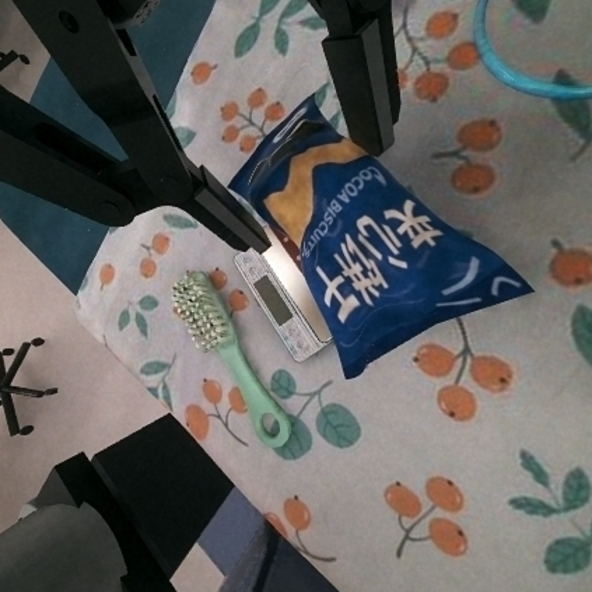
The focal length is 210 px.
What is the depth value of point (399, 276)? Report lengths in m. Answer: about 0.073 metres
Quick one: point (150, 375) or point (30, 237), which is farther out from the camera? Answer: point (30, 237)
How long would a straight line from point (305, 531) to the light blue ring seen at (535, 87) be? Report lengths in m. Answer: about 0.334 metres
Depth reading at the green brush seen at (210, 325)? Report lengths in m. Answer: about 0.168 metres
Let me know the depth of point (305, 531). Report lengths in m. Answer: about 0.158 metres
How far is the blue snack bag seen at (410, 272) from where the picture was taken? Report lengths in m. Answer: about 0.072 metres
